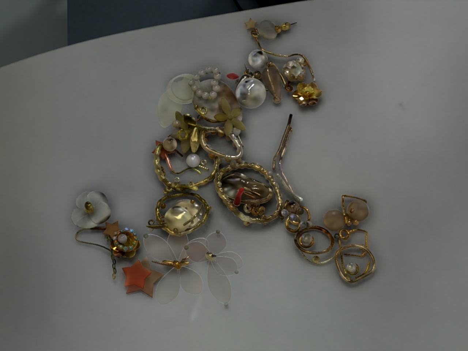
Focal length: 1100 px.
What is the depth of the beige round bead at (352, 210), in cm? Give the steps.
Real size ≈ 1.3 cm
Edge pixels: (342, 210), (369, 210)
Size in the image = 369 − 342 = 27 px
Distance = focal length × real size ÷ size in the image = 1100 × 1.3 ÷ 27 = 53.0 cm
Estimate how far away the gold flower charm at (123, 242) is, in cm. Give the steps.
Real size ≈ 1.4 cm
Edge pixels: (119, 230), (130, 257)
Size in the image = √((130 − 119)² + (257 − 230)²) = 29 px
Distance = focal length × real size ÷ size in the image = 1100 × 1.4 ÷ 29 = 53.1 cm
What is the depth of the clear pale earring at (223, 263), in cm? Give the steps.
Real size ≈ 1.8 cm
Edge pixels: (207, 274), (238, 255)
Size in the image = √((238 − 207)² + (274 − 255)²) = 36 px
Distance = focal length × real size ÷ size in the image = 1100 × 1.8 ÷ 36 = 55.0 cm
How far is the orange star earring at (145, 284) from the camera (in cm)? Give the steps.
Real size ≈ 1.9 cm
Edge pixels: (134, 262), (152, 297)
Size in the image = √((152 − 134)² + (297 − 262)²) = 39 px
Distance = focal length × real size ÷ size in the image = 1100 × 1.9 ÷ 39 = 53.6 cm
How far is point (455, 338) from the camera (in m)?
0.535
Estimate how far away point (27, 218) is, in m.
0.556
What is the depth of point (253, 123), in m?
0.576
